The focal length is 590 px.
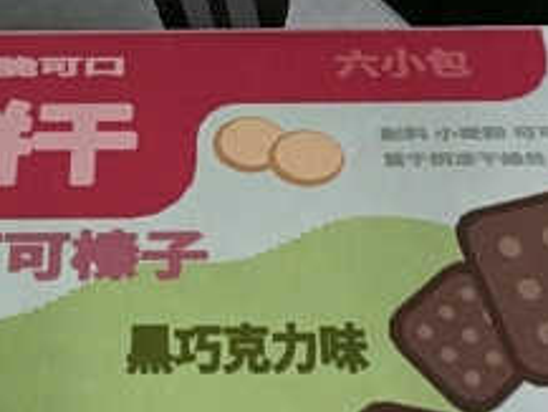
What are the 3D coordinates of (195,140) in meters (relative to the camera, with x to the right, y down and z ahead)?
(-0.015, -0.012, 0.114)

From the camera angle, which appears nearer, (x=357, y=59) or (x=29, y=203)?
(x=29, y=203)

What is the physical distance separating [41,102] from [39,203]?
22 mm

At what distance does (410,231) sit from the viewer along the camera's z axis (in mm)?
111

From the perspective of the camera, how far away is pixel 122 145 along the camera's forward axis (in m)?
0.11

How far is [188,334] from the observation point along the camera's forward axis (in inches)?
3.87

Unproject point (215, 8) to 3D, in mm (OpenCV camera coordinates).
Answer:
(-12, -40, 124)

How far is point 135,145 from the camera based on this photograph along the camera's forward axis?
0.11 metres

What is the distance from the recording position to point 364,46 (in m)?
0.13

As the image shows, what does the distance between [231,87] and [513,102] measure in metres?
0.06

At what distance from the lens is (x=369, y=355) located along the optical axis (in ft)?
0.33

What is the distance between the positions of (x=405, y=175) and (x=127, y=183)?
0.05 metres

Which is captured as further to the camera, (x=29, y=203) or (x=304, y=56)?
(x=304, y=56)

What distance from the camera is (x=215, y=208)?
0.11 meters

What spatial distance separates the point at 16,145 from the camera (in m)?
0.11

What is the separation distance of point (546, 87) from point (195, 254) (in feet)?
0.26

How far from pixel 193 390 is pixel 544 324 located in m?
0.06

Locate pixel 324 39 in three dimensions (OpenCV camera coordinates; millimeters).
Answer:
(10, -34, 127)

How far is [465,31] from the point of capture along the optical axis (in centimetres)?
13.2
